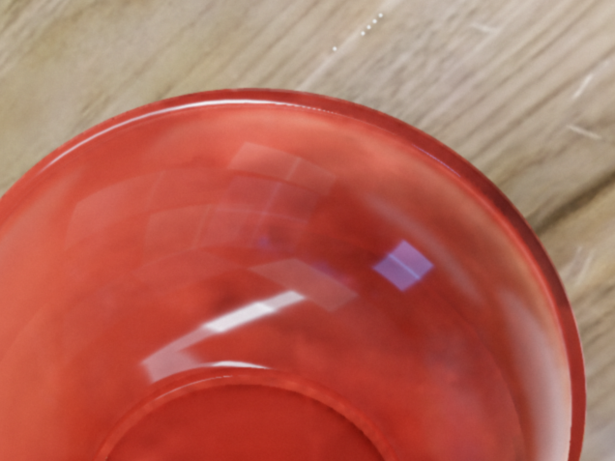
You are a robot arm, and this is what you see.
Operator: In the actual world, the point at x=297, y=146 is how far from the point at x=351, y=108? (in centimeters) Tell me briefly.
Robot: About 2.2 cm apart.
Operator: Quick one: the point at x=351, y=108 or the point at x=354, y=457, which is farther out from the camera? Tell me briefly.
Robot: That's the point at x=351, y=108.
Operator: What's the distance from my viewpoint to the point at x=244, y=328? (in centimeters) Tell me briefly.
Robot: 18.0 cm from the camera.
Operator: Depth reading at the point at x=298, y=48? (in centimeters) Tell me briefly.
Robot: Close to 31.0 cm.
